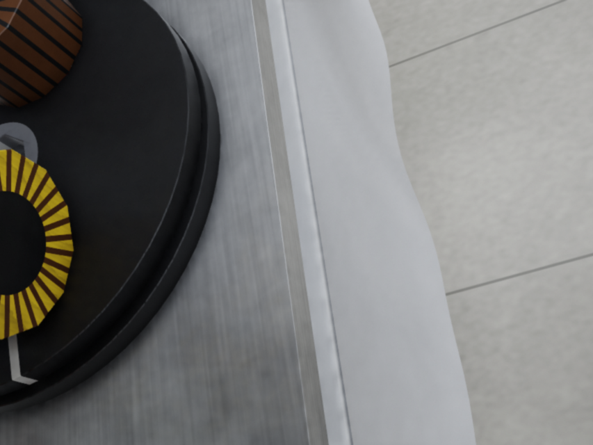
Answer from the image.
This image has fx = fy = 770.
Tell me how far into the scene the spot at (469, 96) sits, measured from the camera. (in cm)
~131.1 cm.
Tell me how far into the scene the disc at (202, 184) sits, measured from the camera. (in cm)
~21.3 cm.
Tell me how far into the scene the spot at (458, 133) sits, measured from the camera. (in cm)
~129.5 cm.
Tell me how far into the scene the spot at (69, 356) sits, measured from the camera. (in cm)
~20.7 cm.
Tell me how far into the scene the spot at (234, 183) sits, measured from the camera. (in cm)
~21.7 cm.
